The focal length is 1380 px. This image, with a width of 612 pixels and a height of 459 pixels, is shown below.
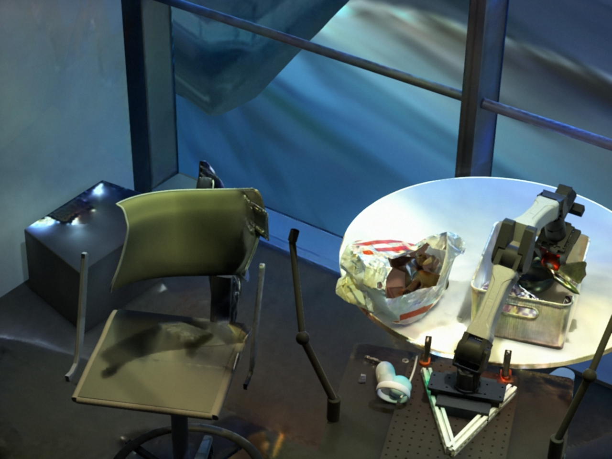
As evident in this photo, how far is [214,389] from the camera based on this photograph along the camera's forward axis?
13.017 ft

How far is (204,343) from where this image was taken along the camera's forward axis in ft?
13.404

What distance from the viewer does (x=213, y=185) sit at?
401.1 centimetres

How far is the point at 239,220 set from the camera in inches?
154.28

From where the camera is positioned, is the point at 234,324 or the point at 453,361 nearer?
the point at 453,361

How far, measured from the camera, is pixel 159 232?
3900mm

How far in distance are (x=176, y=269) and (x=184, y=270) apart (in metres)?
0.023

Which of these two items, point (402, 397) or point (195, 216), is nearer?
point (402, 397)

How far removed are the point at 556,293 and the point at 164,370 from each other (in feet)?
3.937

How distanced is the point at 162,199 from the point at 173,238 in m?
0.118

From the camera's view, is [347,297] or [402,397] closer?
[402,397]

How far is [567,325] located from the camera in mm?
3913

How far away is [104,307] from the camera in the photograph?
5240 mm

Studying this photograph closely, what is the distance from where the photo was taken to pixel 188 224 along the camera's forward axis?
391.1 centimetres

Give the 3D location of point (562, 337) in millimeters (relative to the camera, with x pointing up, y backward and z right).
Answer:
(-307, -3925, 729)

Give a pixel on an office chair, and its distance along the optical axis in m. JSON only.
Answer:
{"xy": [156, 351], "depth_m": 4.069}

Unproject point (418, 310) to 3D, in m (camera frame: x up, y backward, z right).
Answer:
(-0.236, -4.018, 0.328)

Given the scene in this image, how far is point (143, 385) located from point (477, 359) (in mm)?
1026

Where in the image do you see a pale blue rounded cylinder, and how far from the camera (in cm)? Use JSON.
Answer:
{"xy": [393, 389], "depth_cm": 361.2}
